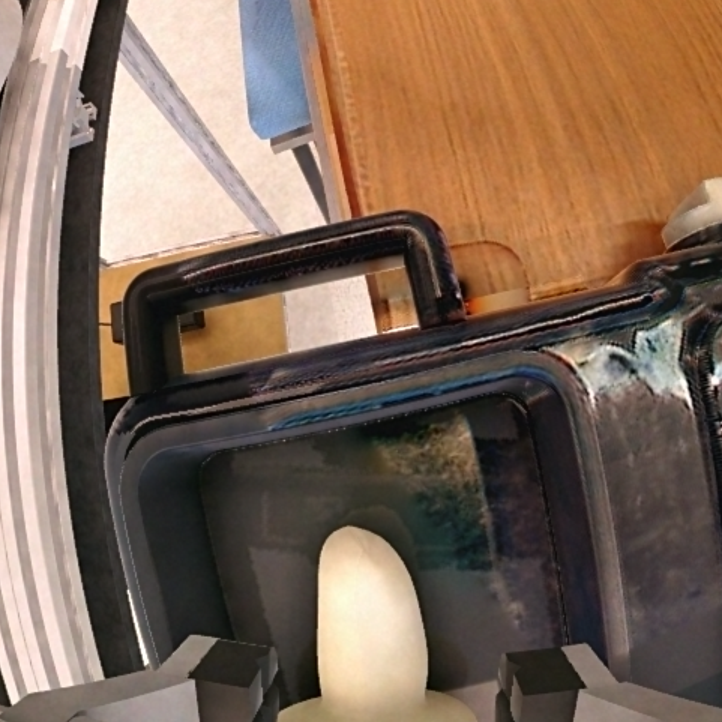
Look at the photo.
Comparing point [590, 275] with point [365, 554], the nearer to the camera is point [365, 554].
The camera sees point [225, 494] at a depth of 13.2 cm.
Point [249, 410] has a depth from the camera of 10.3 cm.
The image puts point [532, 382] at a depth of 10.1 cm.
